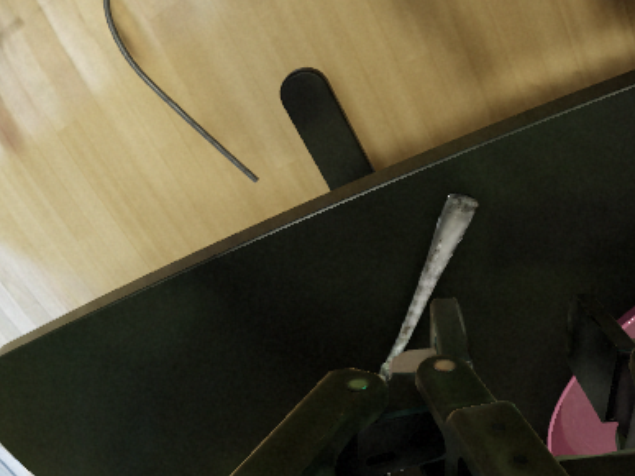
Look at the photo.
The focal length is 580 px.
Is the gripper pointing at the silver metal spoon near 450,220 tightly enough, meaning within 3 cm? (yes/no)
Answer:
yes
Is the gripper pointing at the surface at 621,260 tightly enough, meaning within 5 cm? (yes/no)
Answer:
no
Is the gripper pointing at the surface at 376,233 tightly enough, meaning within 2.2 cm? (yes/no)
Answer:
no
Along the tool's pointing axis, how far past the tip is the silver metal spoon near 450,220 (cm)?
Answer:
roughly 7.2 cm
how far ahead along the gripper direction is the surface at 621,260
Report lengths in cm.
Answer:
roughly 8.0 cm
